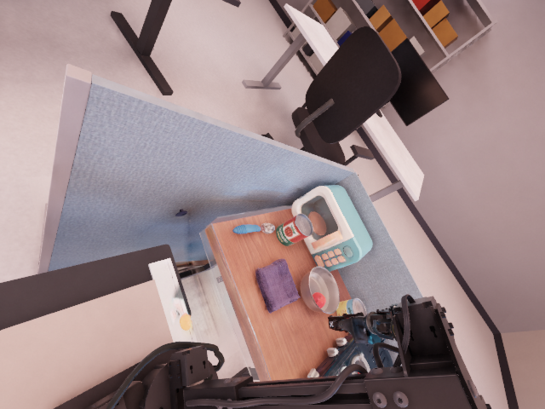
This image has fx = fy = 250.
Tell me the distance from the viewpoint to the teal toy microwave @ [339, 217]. Use cm.
66.9 cm.
what is distance of the point at [331, 210] to the camera
Use cm.
68.3 cm.
The blue handled metal spoon @ [246, 228] or the silver metal bowl @ [314, 284], which one's closer?
The blue handled metal spoon.
Any idea how far the blue handled metal spoon @ [246, 228] is from the silver metal bowl @ [314, 284] in cm?
26.6 cm.
Can you tell how far the purple cloth @ [281, 291] is from the camera in cm?
58.7 cm.
